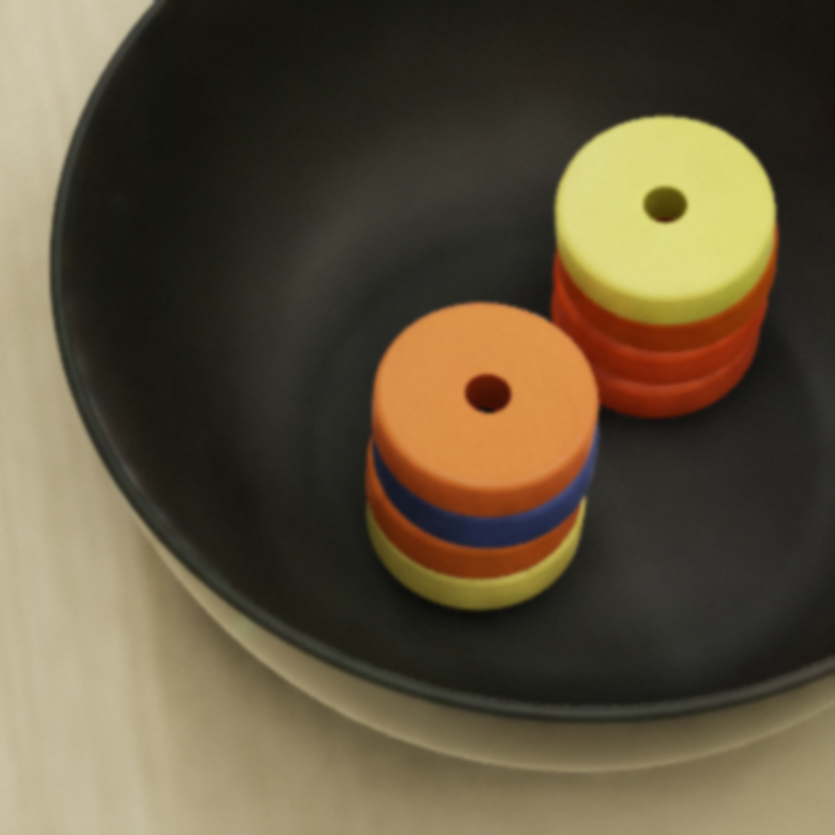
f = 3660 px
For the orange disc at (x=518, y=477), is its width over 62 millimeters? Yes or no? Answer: No
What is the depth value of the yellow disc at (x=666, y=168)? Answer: Approximately 617 millimeters
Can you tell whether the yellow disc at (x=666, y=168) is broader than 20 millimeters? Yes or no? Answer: Yes
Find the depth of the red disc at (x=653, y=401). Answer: Approximately 634 millimeters
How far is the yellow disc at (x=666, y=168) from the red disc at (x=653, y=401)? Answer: Approximately 43 millimeters
